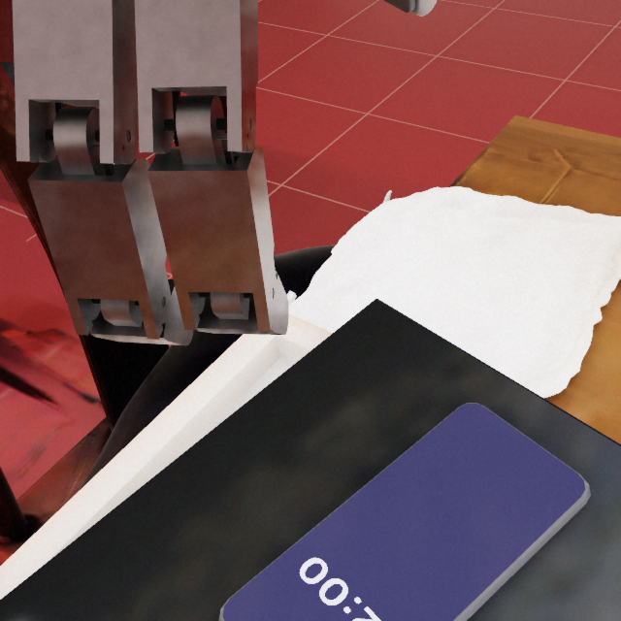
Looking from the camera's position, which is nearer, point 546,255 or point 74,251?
point 74,251

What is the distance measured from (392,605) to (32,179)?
21.4cm

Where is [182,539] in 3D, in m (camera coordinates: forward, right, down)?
(0.365, -0.056, 0.101)

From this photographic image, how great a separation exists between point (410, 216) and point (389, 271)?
0.064 meters

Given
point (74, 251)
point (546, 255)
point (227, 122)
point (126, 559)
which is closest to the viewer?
point (227, 122)

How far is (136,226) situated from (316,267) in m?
0.620

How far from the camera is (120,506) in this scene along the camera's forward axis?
0.382m

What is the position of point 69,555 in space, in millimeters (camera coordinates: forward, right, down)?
(368, -107, 109)

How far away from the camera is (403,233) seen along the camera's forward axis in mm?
570

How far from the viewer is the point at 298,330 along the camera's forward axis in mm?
471

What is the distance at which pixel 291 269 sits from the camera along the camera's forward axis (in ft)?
2.730

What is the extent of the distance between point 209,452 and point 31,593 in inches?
3.87

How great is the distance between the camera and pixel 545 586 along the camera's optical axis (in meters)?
0.325

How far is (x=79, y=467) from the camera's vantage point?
33.55 inches

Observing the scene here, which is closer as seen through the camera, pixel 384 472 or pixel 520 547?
pixel 520 547

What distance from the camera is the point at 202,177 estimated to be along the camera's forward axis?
7.79 inches

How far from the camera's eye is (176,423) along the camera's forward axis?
0.432m
